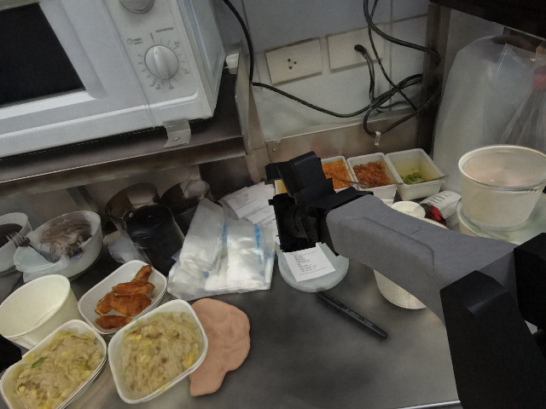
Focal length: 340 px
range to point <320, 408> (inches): 19
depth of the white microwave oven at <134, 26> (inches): 16
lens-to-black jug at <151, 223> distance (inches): 26
